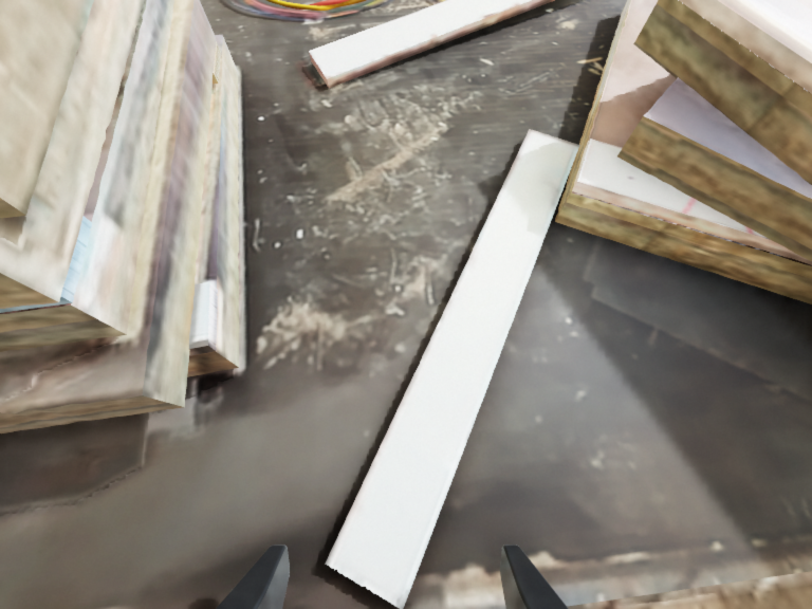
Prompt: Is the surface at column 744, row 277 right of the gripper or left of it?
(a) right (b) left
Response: a

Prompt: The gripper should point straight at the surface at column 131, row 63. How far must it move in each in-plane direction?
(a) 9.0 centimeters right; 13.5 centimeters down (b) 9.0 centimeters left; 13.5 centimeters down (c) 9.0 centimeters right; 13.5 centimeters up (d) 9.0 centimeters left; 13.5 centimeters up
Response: d

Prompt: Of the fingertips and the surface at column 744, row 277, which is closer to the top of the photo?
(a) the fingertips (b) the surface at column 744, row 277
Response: b

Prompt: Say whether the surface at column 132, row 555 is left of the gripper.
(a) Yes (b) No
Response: a

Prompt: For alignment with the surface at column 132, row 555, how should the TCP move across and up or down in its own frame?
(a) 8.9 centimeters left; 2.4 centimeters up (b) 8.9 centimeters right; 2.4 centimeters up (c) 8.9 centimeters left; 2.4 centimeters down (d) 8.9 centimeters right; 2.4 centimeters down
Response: c

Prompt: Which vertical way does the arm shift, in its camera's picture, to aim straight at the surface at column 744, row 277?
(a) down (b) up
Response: b

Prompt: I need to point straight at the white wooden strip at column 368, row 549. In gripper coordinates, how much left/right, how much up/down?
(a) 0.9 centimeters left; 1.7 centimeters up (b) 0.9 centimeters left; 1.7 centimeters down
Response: b

